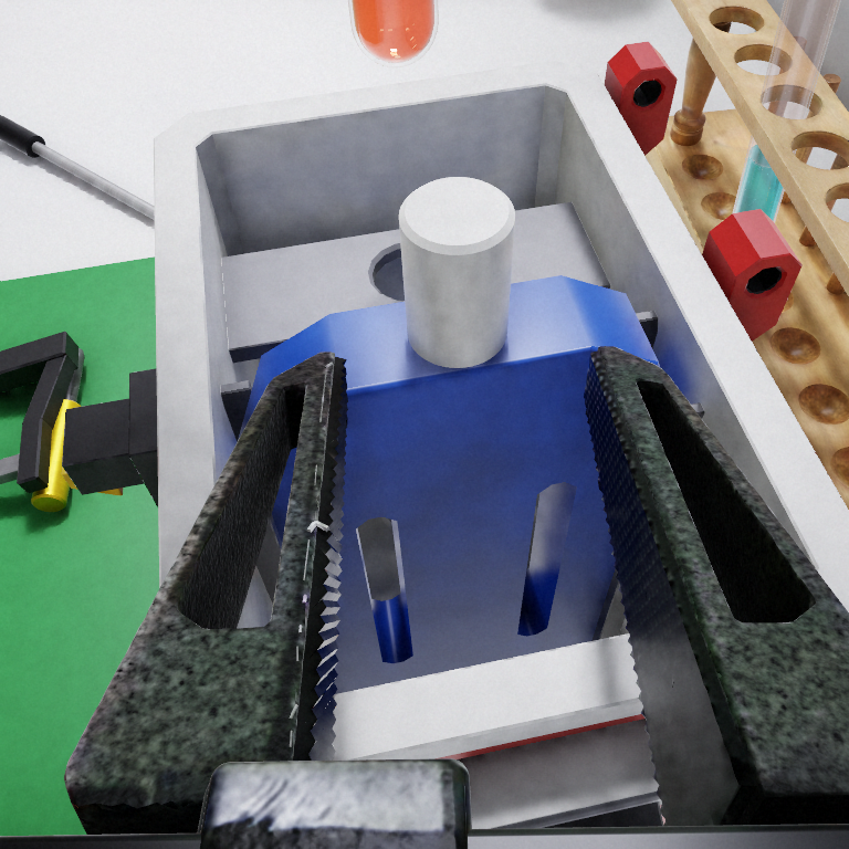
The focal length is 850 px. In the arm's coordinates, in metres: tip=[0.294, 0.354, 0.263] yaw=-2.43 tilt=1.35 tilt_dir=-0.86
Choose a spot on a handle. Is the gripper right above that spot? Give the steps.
Handle: at (49, 352)
Where the gripper would land: (464, 722)
Gap right in the image ~ -0.158 m
Gap up in the image ~ 0.143 m
Image right, in the arm's axes = (cos(yaw), sin(yaw)) = (cos(-2.43), sin(-2.43)) = (-0.757, -0.653)
Image up, in the arm's axes = (-sin(yaw), cos(yaw)) = (0.653, -0.757)
Move = gap right * image right + gap up * image up = -0.158 * (-0.757, -0.653) + 0.143 * (0.653, -0.757) = (0.213, -0.005) m
Target = tip + move = (0.294, 0.354) + (0.213, -0.005) = (0.507, 0.349) m
Distance to move = sqrt(0.213**2 + (-0.005)**2) = 0.213 m
Lined up (within 0.02 m)? 0.213 >= 0.02, so no
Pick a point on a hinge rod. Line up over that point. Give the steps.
Hinge rod: at (19, 134)
Where the gripper would land: (464, 722)
Gap right in the image ~ -0.220 m
Gap up in the image ~ 0.307 m
Image right, in the arm's axes = (cos(yaw), sin(yaw)) = (cos(-2.43), sin(-2.43)) = (-0.757, -0.653)
Image up, in the arm's axes = (-sin(yaw), cos(yaw)) = (0.653, -0.757)
Move = gap right * image right + gap up * image up = -0.220 * (-0.757, -0.653) + 0.307 * (0.653, -0.757) = (0.367, -0.089) m
Target = tip + move = (0.294, 0.354) + (0.367, -0.089) = (0.661, 0.265) m
Distance to move = sqrt(0.367**2 + (-0.089)**2) = 0.378 m
Lined up before the move (within 0.02 m)? 0.378 >= 0.02, so no
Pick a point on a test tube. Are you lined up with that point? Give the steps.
Test tube: at (795, 93)
Where the gripper would land: (464, 722)
Gap right in the image ~ 0.125 m
Gap up in the image ~ 0.192 m
Image right, in the arm's axes = (cos(yaw), sin(yaw)) = (cos(-2.43), sin(-2.43)) = (-0.757, -0.653)
Image up, in the arm's axes = (-sin(yaw), cos(yaw)) = (0.653, -0.757)
Move = gap right * image right + gap up * image up = 0.125 * (-0.757, -0.653) + 0.192 * (0.653, -0.757) = (0.031, -0.227) m
Target = tip + move = (0.294, 0.354) + (0.031, -0.227) = (0.325, 0.127) m
Distance to move = sqrt(0.031**2 + (-0.227)**2) = 0.229 m
Lined up (within 0.02 m)? 0.229 >= 0.02, so no
